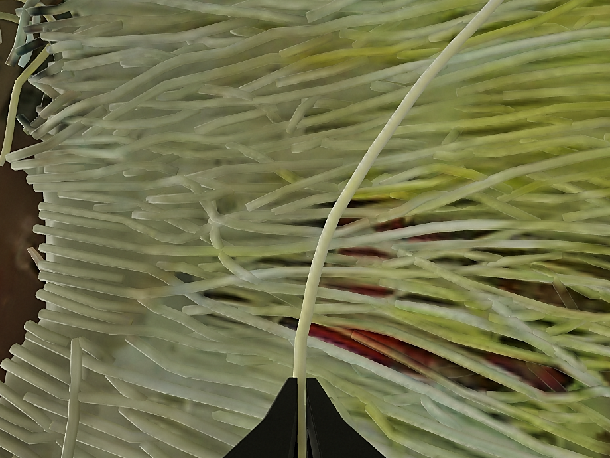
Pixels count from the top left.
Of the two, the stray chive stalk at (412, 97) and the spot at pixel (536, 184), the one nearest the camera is the stray chive stalk at (412, 97).
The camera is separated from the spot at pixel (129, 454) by 18.7cm.
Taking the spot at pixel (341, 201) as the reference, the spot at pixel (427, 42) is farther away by 4.7cm.
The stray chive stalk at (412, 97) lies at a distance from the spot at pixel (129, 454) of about 17.4cm.
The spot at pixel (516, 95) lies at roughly 19.9cm from the camera.
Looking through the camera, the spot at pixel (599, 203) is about 19.3cm away.
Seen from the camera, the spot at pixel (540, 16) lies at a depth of 19.5cm.
